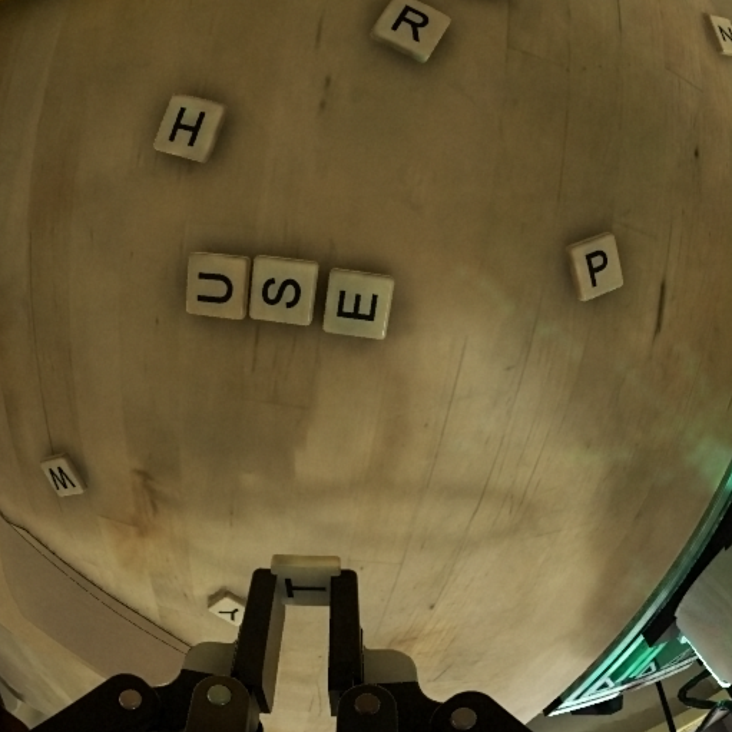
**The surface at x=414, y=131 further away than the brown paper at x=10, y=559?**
No

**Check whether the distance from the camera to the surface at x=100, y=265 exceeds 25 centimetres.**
No

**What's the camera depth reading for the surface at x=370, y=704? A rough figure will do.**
The camera is 6 centimetres from the surface at x=370, y=704.

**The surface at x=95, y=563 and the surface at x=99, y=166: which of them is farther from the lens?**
The surface at x=95, y=563, by depth.

